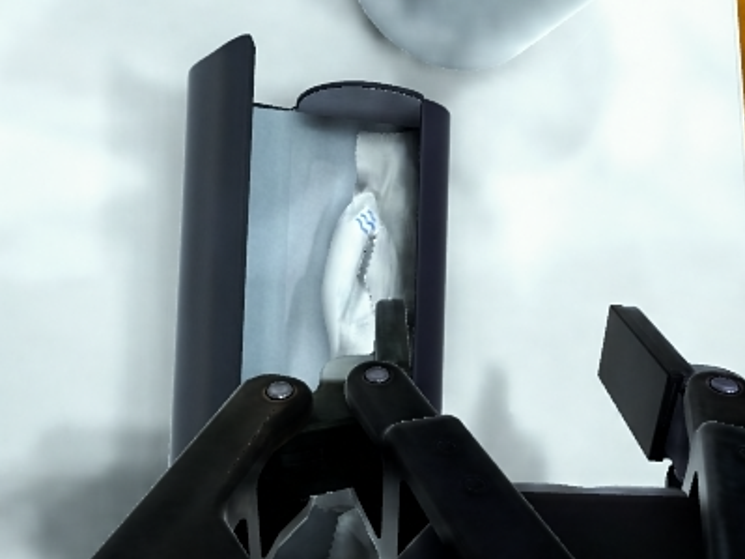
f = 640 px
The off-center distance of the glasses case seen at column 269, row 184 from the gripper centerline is 7.2 cm to the left.
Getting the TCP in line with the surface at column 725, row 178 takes 12.2 cm to the right and 1.1 cm up.
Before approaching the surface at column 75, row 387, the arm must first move 13.0 cm to the left and 3.3 cm down.
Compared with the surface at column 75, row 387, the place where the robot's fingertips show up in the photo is higher.
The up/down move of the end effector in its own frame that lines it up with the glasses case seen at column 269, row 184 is 2.4 cm up.
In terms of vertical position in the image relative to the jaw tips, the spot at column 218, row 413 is further down.
